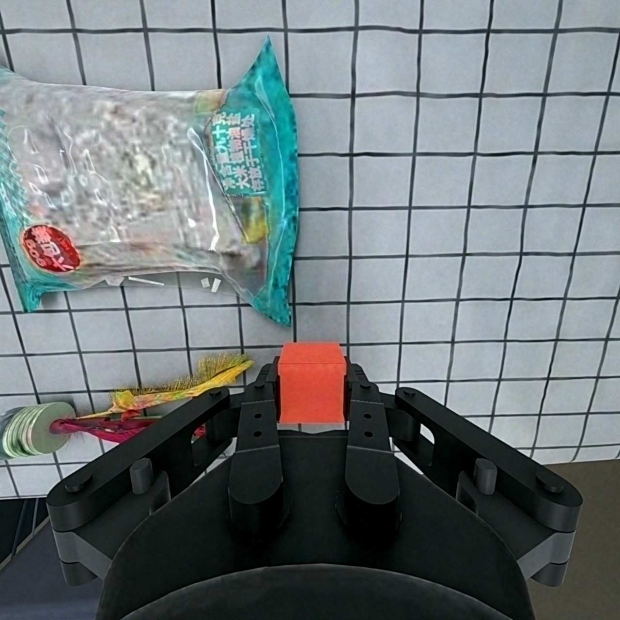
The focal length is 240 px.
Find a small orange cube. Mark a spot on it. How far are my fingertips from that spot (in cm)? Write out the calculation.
Where the fingertips would meet: at (311, 375), depth: about 15.1 cm
Small orange cube: at (322, 402), depth: about 12.8 cm
Ahead = object depth - fingertip depth = 12.8 - 15.1 = -2.3 cm
Right of the fingertips: about 0.6 cm
Down from the fingertips: about 0.9 cm
Straight-line distance = sqrt(ahead^2 + right^2 + down^2) = sqrt((-2.3)^2 + 0.6^2 + 0.9^2) = 2.5 cm
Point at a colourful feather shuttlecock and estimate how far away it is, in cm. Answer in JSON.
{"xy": [37, 422], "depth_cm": 18.7}
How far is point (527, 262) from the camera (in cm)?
20.1
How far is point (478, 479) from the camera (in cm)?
6.7
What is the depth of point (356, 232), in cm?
19.3
